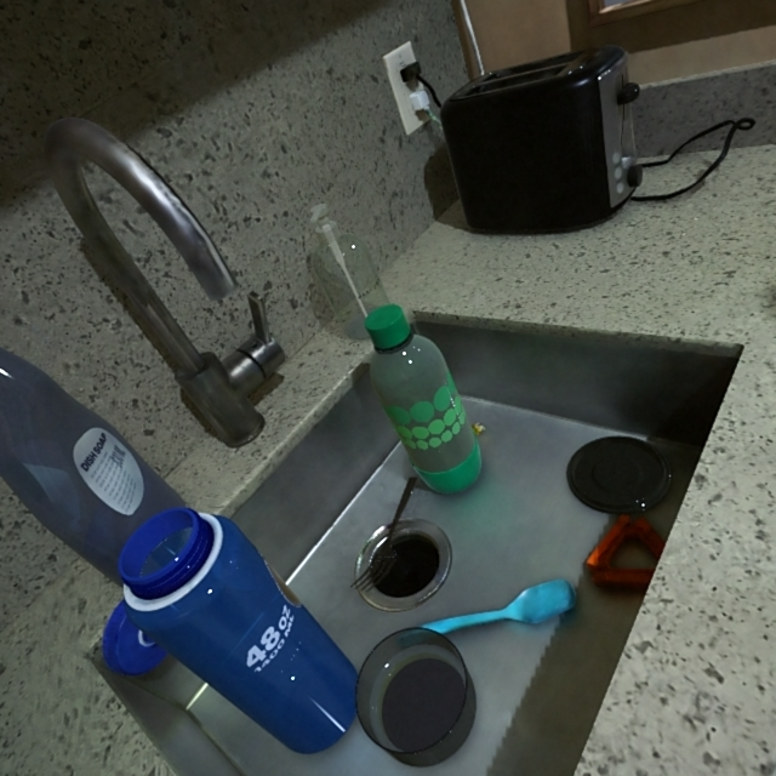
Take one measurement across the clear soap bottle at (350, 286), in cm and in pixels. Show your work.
True span ~ 7.2 cm
Opposite edges: (327, 298), (378, 274)
Apparent span = sqrt((378 - 327)**2 + (298 - 274)**2) = 56 px
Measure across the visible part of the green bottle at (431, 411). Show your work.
True span ~ 8.2 cm
Opposite edges: (394, 428), (460, 399)
Apparent span = sqrt((460 - 394)**2 + (428 - 399)**2) = 72 px
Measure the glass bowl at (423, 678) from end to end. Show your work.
True span ~ 10.7 cm
Opposite edges: (361, 725), (469, 672)
Apparent span = sqrt((469 - 361)**2 + (725 - 672)**2) = 120 px
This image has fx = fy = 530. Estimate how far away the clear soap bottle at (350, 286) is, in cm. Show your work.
Depth = focal length * true span / apparent span = 530 * 7.2 / 56 = 68.1 cm
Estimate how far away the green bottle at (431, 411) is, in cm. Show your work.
Depth = focal length * true span / apparent span = 530 * 8.2 / 72 = 60.4 cm
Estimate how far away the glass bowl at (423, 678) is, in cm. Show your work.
Depth = focal length * true span / apparent span = 530 * 10.7 / 120 = 47.3 cm
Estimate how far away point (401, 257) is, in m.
0.867
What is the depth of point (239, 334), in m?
0.677
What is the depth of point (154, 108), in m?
0.554
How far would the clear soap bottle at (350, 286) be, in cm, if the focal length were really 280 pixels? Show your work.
Depth = focal length * true span / apparent span = 280 * 7.2 / 56 = 36.0 cm
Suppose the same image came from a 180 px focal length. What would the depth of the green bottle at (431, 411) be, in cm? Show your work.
Depth = focal length * true span / apparent span = 180 * 8.2 / 72 = 20.5 cm
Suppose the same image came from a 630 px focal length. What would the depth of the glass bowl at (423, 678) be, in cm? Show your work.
Depth = focal length * true span / apparent span = 630 * 10.7 / 120 = 56.2 cm
